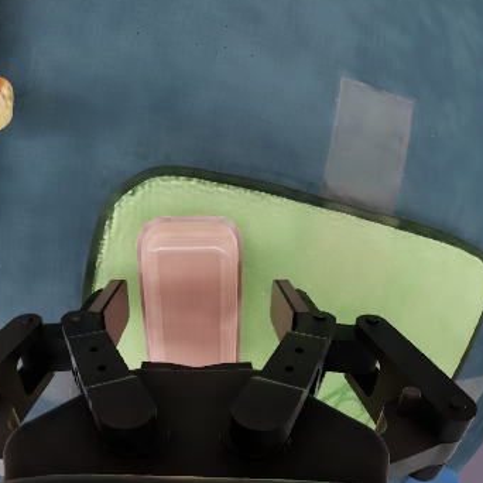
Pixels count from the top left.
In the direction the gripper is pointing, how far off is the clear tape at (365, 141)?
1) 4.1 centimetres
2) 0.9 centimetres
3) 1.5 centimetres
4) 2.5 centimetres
4)
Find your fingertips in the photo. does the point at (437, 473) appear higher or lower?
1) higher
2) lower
2)
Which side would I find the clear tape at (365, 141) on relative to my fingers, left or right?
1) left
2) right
2)
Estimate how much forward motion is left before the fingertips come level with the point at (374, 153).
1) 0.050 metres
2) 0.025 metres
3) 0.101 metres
2)
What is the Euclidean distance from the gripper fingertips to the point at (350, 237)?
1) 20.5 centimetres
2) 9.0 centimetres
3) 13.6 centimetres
2)
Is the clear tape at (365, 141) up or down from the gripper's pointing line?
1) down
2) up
2)
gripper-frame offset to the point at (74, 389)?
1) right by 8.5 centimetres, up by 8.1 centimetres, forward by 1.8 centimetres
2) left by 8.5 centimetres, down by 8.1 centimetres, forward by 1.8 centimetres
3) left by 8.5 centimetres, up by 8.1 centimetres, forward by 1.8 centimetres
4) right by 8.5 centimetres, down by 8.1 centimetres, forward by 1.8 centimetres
2)
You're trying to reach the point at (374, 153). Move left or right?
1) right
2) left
1)
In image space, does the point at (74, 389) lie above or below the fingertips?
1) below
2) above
1)
